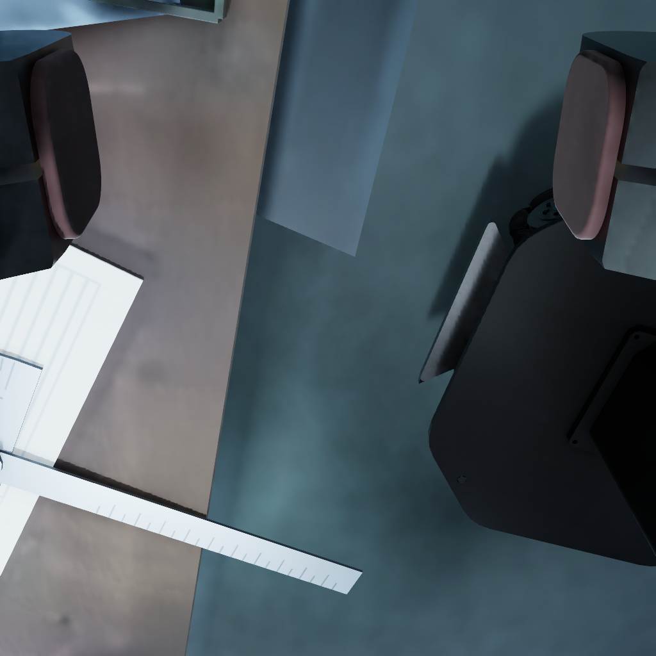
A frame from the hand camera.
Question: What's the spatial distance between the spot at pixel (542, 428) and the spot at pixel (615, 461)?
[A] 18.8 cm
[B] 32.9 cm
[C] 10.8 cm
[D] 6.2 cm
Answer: [C] 10.8 cm

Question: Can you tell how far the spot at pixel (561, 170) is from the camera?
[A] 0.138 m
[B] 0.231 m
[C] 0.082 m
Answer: [A] 0.138 m

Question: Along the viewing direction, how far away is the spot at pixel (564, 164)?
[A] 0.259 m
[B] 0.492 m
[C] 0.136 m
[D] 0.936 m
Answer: [C] 0.136 m

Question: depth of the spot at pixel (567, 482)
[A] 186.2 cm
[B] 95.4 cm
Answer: [B] 95.4 cm

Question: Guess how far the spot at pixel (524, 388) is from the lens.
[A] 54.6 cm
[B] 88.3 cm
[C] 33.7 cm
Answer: [B] 88.3 cm

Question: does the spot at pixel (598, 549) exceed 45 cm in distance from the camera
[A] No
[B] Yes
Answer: [B] Yes

